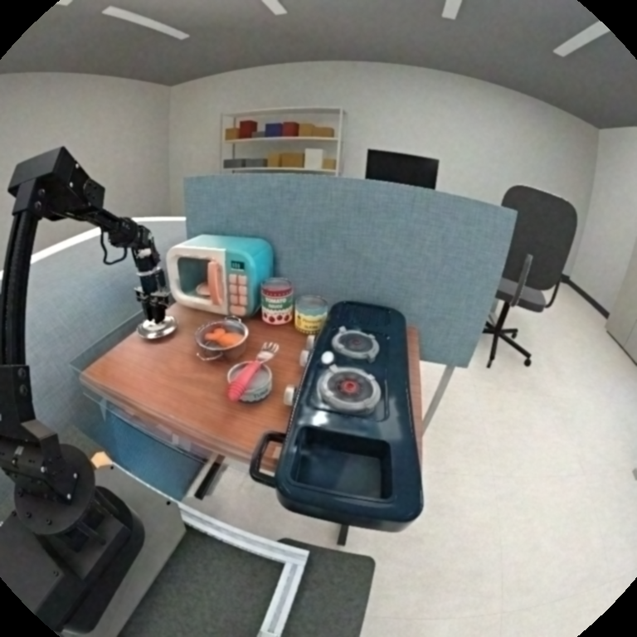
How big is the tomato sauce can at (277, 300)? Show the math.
True span ≈ 10.3 cm
Opposite edges: (277, 278), (277, 325)
Span in the image = 325 - 278 = 47 px
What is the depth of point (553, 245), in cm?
111.0
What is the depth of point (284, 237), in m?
0.61
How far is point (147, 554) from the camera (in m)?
0.19
